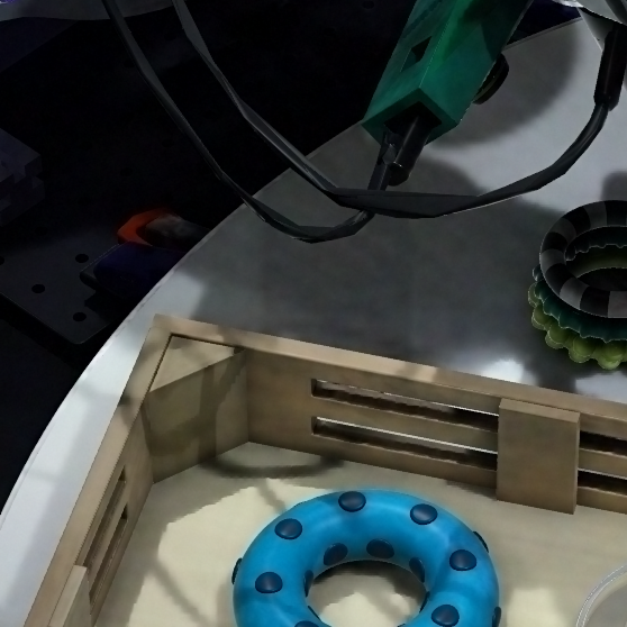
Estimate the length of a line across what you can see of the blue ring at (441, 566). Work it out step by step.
Physical span ≈ 9.2 cm
Edge pixels: (240, 557), (491, 557)
Span in pixels = 491 − 240 = 251 px
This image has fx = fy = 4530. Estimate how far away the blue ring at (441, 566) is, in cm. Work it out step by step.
Distance = focal length × physical span ÷ span in pixels = 4530 × 9.2 ÷ 251 = 166.0 cm
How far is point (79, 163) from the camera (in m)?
1.99
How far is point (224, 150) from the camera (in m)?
1.99
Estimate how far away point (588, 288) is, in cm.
175.0
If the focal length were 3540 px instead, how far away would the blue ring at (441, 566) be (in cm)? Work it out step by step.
Distance = focal length × physical span ÷ span in pixels = 3540 × 9.2 ÷ 251 = 129.8 cm
